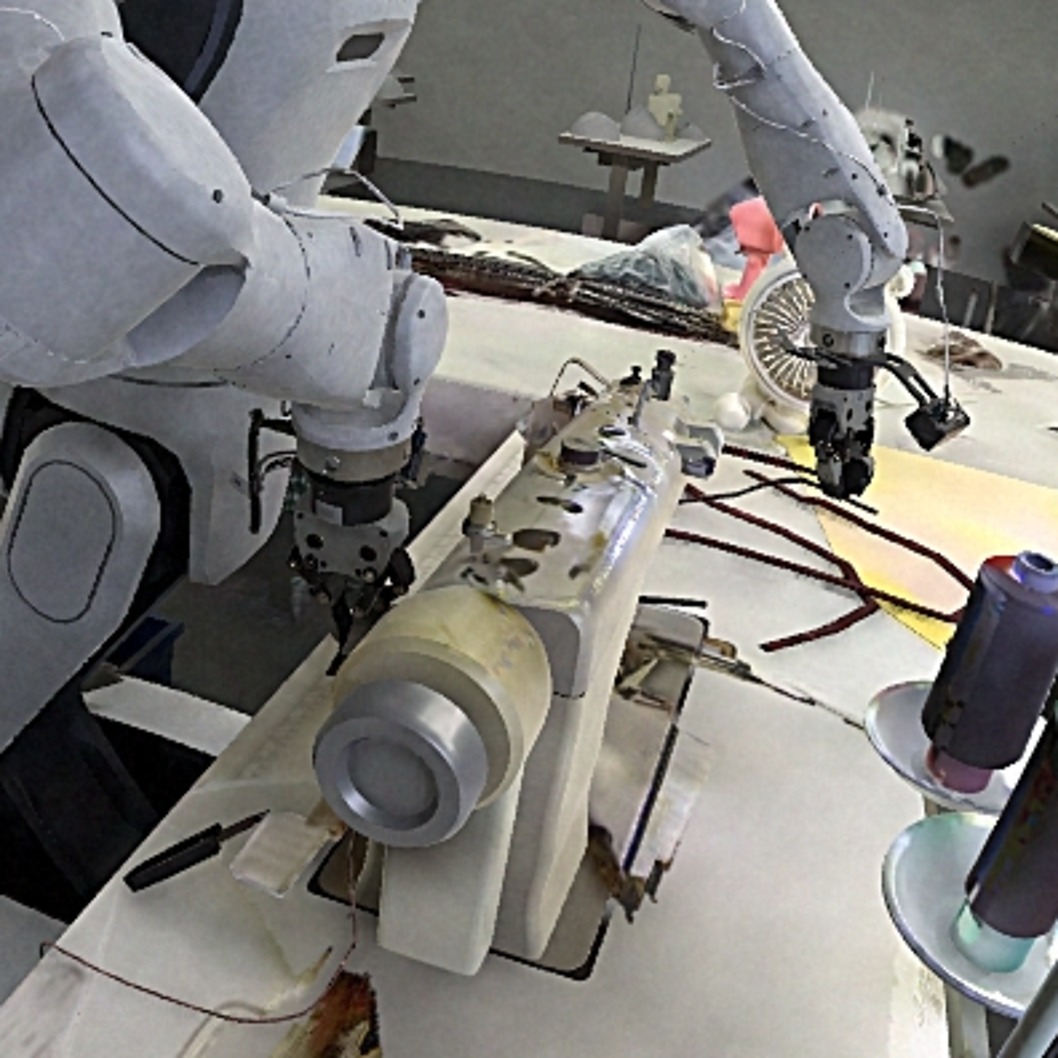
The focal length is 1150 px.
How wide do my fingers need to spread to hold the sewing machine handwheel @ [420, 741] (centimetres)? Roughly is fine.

8

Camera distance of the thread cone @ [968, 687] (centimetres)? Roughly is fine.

54

